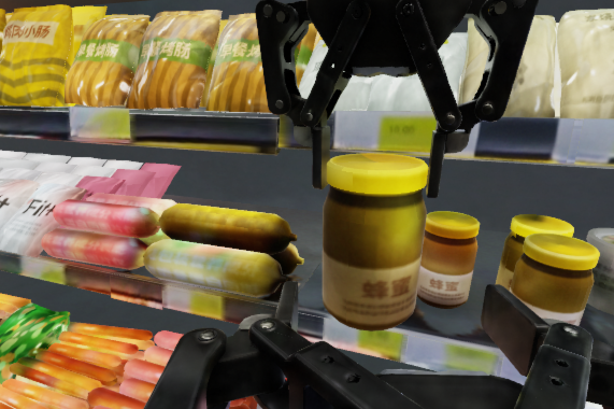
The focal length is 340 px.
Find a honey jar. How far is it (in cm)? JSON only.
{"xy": [354, 215], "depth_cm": 19.9}
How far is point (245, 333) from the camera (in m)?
0.115
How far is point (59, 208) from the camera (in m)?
0.523
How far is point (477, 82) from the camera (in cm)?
30.1
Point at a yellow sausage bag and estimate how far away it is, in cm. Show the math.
Pixel: (38, 38)
Opposite edges: (1, 55), (74, 55)
Span in pixels = 74 - 1 = 73 px
Real span ≈ 10.1 cm
Depth = focal length × real span / span in pixels = 340 × 10.1 / 73 = 47.0 cm
